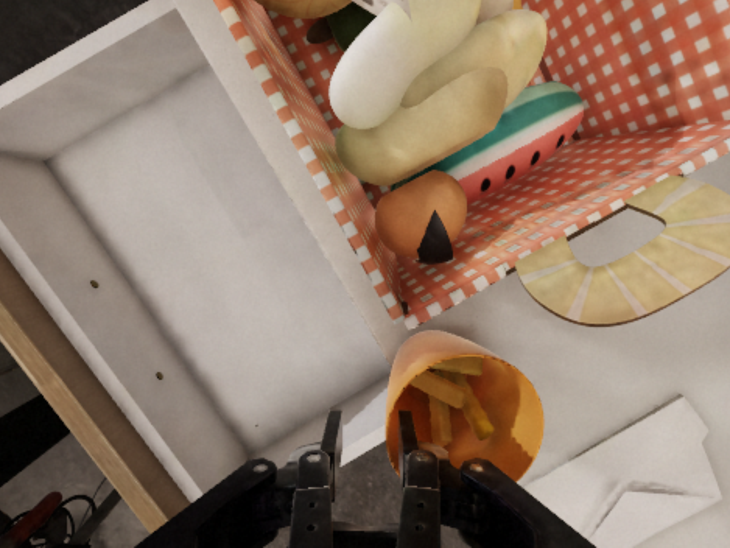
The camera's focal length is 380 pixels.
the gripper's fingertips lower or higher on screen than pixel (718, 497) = higher
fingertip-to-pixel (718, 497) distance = 11 inches
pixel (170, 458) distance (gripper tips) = 9 inches
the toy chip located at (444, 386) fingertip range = 2 inches
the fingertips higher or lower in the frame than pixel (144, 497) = higher
